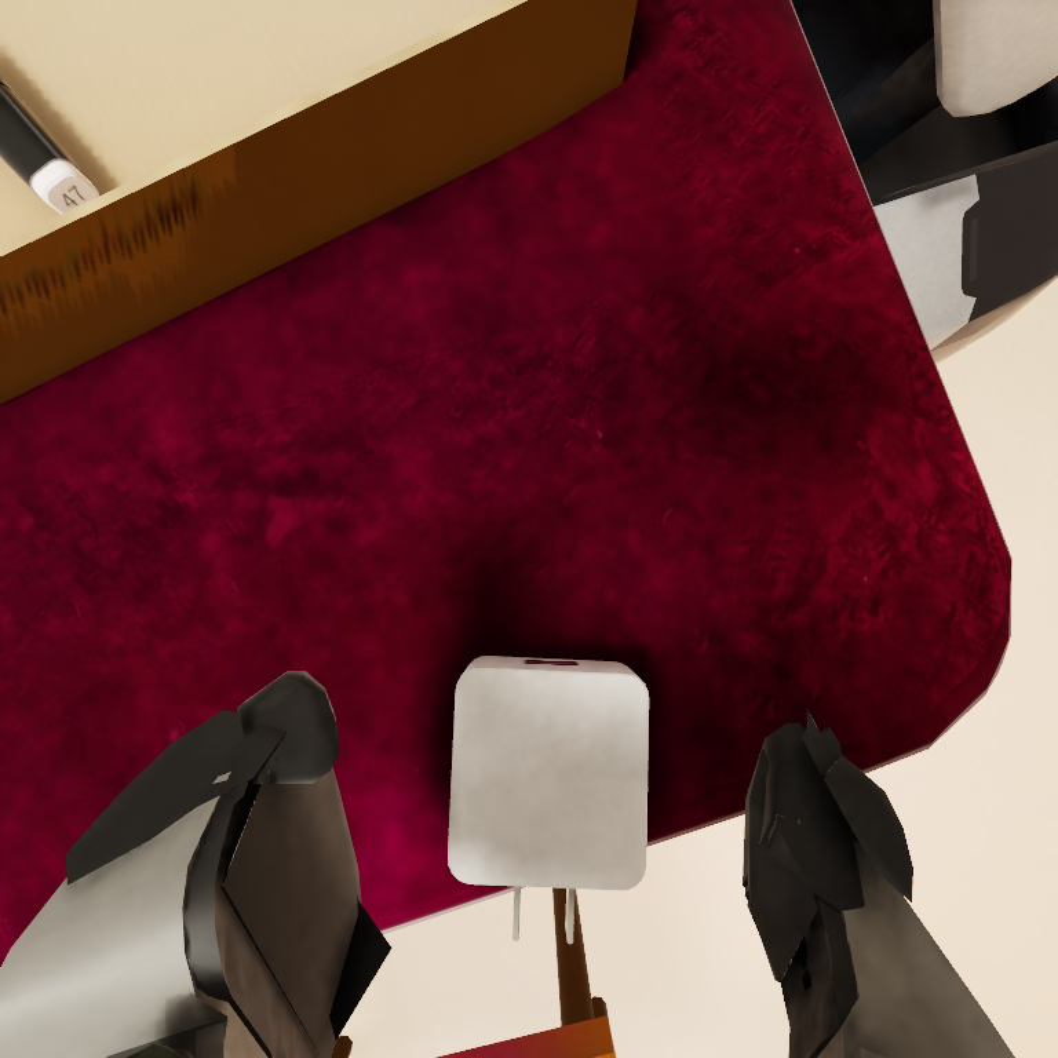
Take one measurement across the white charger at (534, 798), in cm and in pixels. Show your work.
Physical size ~ 4.4 cm
Opposite edges: (450, 795), (647, 804)
Apparent size = sqrt((647 - 450)**2 + (804 - 795)**2) = 197 px
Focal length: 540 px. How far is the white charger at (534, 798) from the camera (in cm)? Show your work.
Depth = focal length * physical size / apparent size = 540 * 4.4 / 197 = 12.1 cm
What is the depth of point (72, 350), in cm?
14.7
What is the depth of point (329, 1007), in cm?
8.2
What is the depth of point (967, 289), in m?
0.570
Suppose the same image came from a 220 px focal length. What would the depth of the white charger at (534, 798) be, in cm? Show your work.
Depth = focal length * physical size / apparent size = 220 * 4.4 / 197 = 4.9 cm
